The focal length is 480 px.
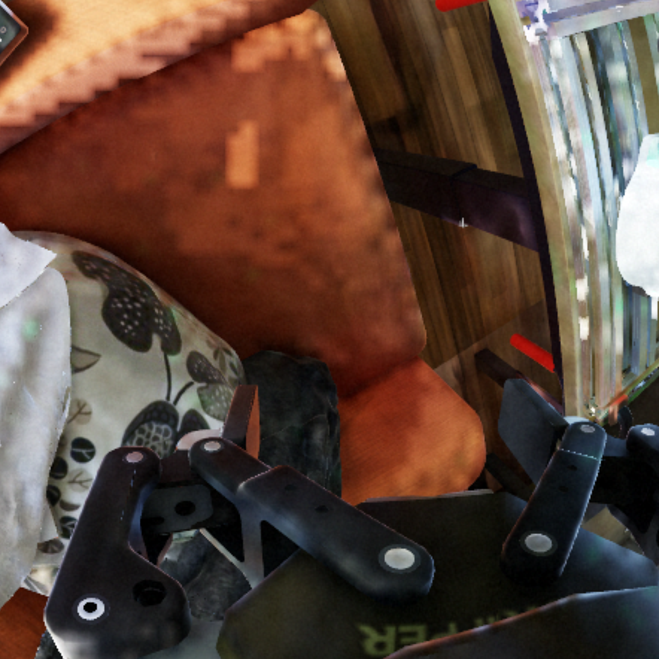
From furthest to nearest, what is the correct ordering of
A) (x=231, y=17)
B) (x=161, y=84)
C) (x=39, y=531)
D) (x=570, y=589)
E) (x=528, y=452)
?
1. (x=161, y=84)
2. (x=231, y=17)
3. (x=39, y=531)
4. (x=528, y=452)
5. (x=570, y=589)

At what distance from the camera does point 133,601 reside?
63mm

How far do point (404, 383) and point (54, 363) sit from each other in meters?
0.541

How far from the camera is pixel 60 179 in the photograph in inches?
18.87

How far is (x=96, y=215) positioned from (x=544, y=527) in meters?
0.560

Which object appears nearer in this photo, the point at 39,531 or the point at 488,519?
the point at 488,519

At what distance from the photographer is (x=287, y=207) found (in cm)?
59.1

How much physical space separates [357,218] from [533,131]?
284 millimetres

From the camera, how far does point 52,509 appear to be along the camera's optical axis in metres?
0.311

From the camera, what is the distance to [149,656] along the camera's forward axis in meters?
0.061

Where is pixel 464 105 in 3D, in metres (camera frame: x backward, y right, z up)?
(-1.145, 0.363, 0.590)

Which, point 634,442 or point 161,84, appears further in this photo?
point 161,84

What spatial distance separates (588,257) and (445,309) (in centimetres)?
93.4

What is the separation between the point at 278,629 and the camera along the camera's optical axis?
0.209ft

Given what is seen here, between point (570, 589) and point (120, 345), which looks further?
point (120, 345)

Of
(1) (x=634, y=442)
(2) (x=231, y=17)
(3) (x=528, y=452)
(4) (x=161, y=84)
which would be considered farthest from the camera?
(4) (x=161, y=84)

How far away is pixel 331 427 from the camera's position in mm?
512

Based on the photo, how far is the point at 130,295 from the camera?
423 millimetres

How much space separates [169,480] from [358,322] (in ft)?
1.980

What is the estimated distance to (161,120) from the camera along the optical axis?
1.626 feet

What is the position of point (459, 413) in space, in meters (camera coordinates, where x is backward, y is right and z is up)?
(-0.660, 0.185, -0.120)

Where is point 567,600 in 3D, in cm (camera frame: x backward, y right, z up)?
(-4.1, 2.5, -2.9)
